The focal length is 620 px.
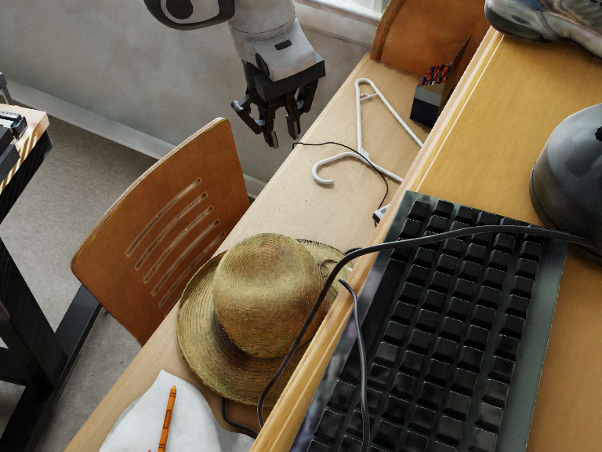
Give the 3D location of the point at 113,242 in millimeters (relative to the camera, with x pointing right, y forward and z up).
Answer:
(-319, 1059, -27)

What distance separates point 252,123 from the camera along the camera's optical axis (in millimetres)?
901

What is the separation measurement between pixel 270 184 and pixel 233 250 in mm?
275

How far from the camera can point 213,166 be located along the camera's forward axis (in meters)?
1.207

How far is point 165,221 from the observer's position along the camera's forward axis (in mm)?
1164

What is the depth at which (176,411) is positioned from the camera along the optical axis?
869 millimetres

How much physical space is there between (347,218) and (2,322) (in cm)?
75.0

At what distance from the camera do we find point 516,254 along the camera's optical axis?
20.05 inches

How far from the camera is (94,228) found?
1.022 meters

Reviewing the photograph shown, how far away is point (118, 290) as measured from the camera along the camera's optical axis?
3.578 feet

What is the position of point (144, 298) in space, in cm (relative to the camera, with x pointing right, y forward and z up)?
(-29.1, 116.0, -13.5)

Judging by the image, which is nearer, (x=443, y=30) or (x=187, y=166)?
(x=187, y=166)

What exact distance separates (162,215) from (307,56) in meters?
0.500

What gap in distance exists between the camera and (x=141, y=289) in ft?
3.762

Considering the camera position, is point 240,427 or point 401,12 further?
point 401,12

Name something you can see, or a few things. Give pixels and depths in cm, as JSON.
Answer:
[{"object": "white coat hanger", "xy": [373, 85], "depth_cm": 131.9}]

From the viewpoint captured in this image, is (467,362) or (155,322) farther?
(155,322)

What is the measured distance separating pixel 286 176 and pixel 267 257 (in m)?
0.308
